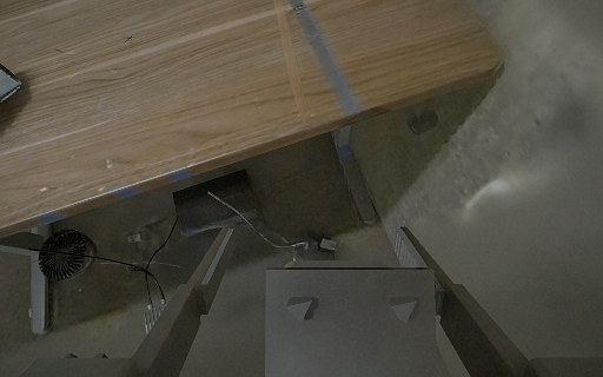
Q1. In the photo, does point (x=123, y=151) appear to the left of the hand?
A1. yes

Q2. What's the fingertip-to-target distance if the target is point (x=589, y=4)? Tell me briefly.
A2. Straight-line range from the fingertips to point (x=589, y=4): 14.1 inches.

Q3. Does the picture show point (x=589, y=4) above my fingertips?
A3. Yes.

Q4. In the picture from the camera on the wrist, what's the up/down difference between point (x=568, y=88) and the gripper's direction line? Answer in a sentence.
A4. In the eye-in-hand camera, the up/down gap between the gripper's aim and point (x=568, y=88) is 3.1 inches up.

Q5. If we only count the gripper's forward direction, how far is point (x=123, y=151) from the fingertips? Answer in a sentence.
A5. The forward distance from the fingertips along the gripper's pointing direction to point (x=123, y=151) is 8.7 inches.

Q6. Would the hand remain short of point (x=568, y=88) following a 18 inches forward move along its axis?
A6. no

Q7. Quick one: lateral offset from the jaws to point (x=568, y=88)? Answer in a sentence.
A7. The TCP must translate sideways to align with point (x=568, y=88), by 11.4 inches to the right.

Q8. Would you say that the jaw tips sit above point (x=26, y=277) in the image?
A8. Yes.

